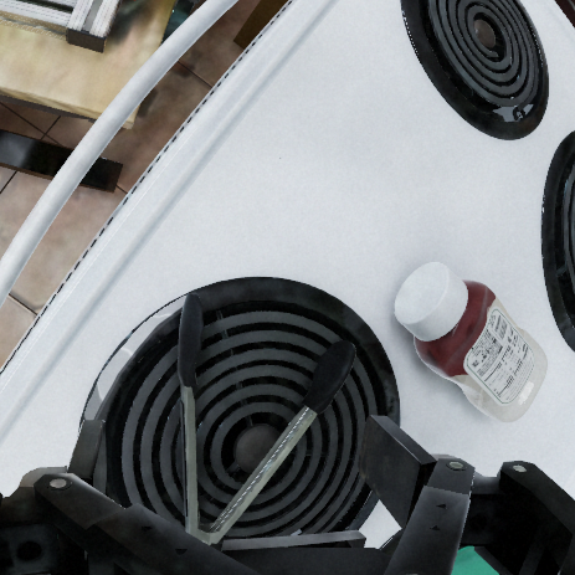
Relative to the camera, the tomato ketchup bottle located at x=509, y=366 sits at a depth of 37 centimetres.
The distance from the camera to pixel x=426, y=529 is 9 centimetres.
Looking through the camera, pixel x=4, y=11 is about 36 centimetres away.
The distance from the camera to pixel x=6, y=442 minus the distance to pixel x=422, y=455 comes out to 13 centimetres.
